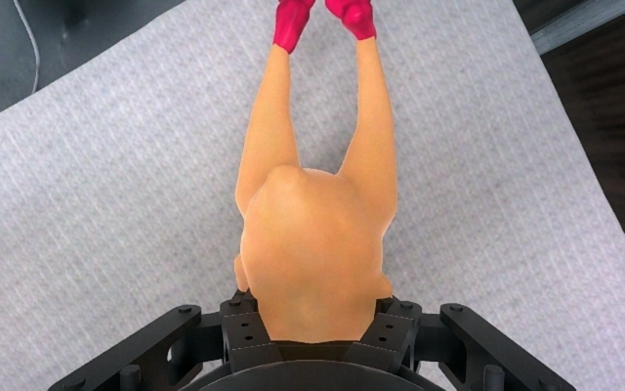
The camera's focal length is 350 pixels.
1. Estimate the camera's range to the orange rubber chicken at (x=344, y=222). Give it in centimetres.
Its depth is about 13.2 cm.
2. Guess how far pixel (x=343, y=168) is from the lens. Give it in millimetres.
It's 168 mm away.
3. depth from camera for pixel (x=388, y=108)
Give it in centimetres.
17.0 cm.
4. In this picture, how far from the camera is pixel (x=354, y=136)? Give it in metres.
Estimated at 0.171 m.
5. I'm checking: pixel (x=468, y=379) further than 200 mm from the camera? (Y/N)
N
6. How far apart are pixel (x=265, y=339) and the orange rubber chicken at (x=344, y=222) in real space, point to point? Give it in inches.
2.0 in or so.
